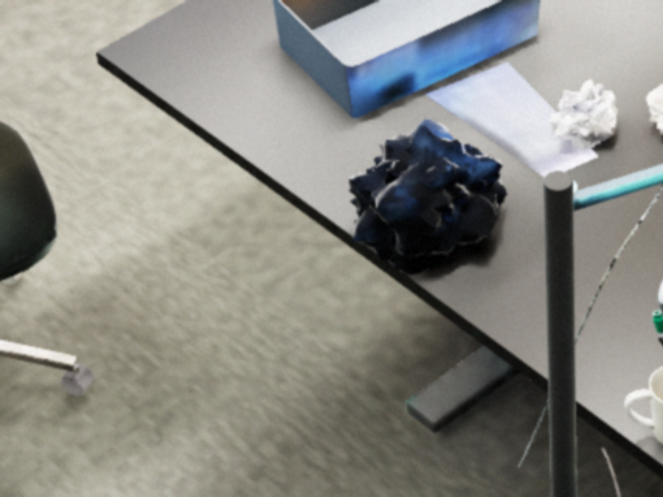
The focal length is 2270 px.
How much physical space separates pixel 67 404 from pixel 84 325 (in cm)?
22.4

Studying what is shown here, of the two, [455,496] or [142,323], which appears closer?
[455,496]

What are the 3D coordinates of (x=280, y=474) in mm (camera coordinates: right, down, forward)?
(-100, 442, 4437)

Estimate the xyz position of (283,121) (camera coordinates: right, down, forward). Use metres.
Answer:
(-0.087, -0.228, 4.079)

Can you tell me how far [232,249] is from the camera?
4903mm

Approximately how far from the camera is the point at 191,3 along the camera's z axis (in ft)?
14.24

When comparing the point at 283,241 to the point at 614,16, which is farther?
the point at 283,241

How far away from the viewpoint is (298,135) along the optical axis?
13.284 ft

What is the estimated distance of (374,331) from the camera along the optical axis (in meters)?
4.70

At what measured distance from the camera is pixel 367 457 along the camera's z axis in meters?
4.46

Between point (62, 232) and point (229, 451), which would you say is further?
point (62, 232)

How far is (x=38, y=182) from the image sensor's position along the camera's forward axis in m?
4.40

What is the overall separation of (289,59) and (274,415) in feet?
2.52

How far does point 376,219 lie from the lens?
3.77 meters

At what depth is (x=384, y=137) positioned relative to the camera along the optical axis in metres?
4.03

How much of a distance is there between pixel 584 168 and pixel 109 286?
129.6 cm

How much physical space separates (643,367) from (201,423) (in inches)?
48.01
